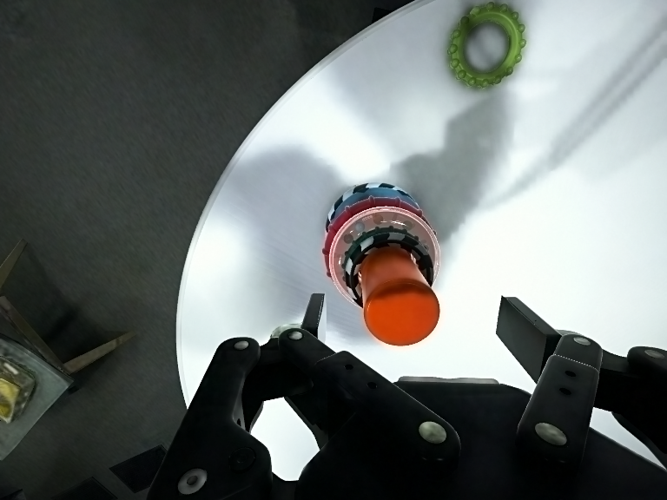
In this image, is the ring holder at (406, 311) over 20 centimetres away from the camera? no
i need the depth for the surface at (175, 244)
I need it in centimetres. ~150.1 centimetres
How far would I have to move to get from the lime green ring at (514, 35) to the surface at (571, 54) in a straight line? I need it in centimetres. ~6.1 centimetres
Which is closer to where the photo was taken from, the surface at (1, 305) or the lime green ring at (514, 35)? the lime green ring at (514, 35)
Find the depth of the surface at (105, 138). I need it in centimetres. ~136.7 centimetres
